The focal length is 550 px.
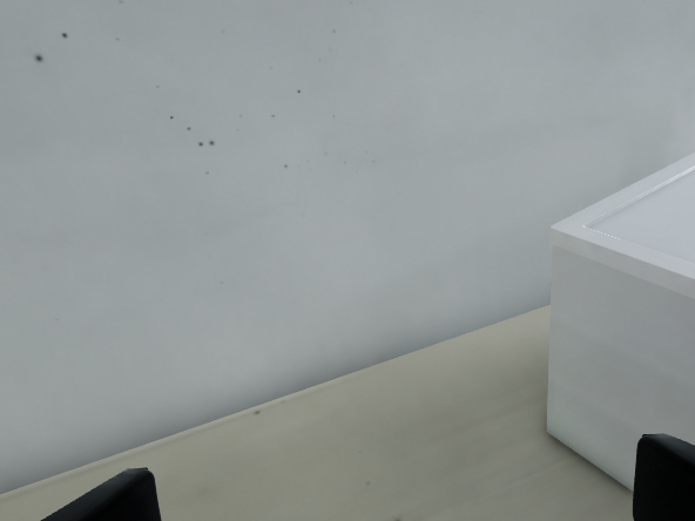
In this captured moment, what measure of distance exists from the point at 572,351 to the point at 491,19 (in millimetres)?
341

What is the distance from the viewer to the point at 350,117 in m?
0.56

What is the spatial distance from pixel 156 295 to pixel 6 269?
0.13 m

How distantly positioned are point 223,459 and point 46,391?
0.627 ft

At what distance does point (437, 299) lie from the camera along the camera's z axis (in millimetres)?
684

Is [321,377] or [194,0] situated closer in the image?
[194,0]

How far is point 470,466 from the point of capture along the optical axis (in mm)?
529

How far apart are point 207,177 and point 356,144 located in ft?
0.49

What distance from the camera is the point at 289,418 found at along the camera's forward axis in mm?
641

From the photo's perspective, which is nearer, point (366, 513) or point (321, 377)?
point (366, 513)

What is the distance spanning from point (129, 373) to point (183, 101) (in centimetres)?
29.1

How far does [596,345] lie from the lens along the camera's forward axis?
17.39 inches

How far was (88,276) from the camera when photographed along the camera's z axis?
554 millimetres

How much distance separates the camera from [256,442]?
2.021ft

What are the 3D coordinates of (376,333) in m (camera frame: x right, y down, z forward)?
(0.039, 0.094, 0.679)

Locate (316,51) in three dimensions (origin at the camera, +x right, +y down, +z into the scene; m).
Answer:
(-0.025, -0.191, 0.527)

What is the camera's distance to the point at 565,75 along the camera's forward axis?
1.992 ft

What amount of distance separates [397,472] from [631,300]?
0.29 metres

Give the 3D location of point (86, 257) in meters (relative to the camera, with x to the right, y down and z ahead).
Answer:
(-0.241, 0.000, 0.546)

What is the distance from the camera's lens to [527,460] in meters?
0.52
